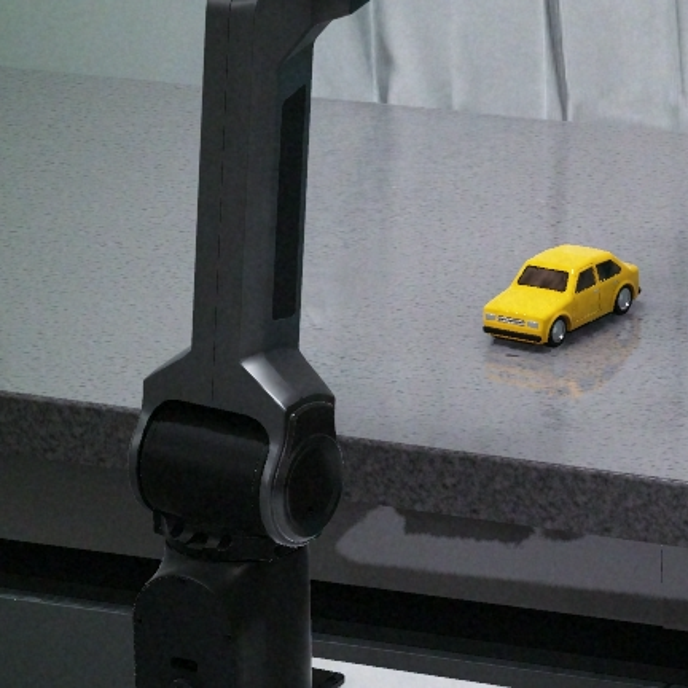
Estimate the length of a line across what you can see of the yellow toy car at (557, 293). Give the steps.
Physical span ≈ 5.2 cm
Edges: (538, 254), (576, 331)
Span in the image = √((576 - 538)² + (331 - 254)²) = 86 px
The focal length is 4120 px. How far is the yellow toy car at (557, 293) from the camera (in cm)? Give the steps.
Depth = focal length · physical span / span in the image = 4120 · 5.2 / 86 = 249.1 cm
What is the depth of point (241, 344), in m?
2.024
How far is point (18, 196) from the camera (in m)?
2.657
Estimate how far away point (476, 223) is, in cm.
257.5
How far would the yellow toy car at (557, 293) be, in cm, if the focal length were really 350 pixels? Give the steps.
Depth = focal length · physical span / span in the image = 350 · 5.2 / 86 = 21.2 cm
